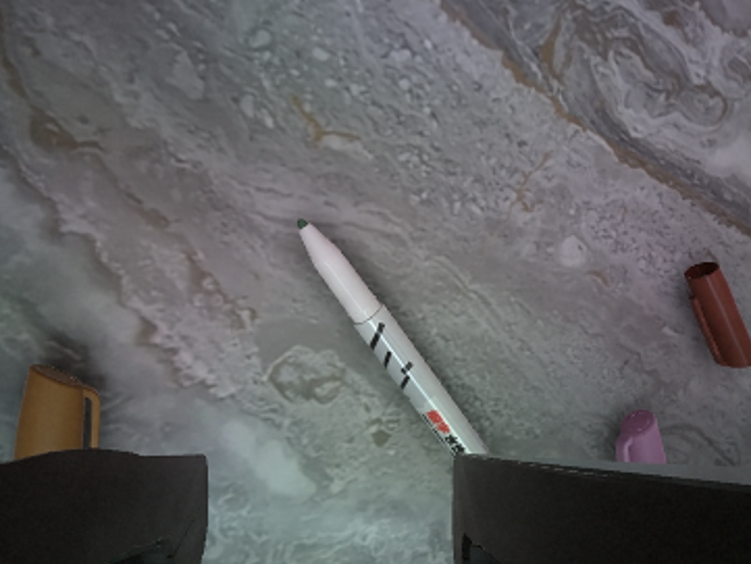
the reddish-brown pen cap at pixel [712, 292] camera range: 17.3 centimetres.
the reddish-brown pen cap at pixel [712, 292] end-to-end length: 4.0 centimetres.
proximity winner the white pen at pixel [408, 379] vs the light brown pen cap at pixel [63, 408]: The light brown pen cap.
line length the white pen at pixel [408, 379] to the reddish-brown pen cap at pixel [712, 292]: 11.2 centimetres.
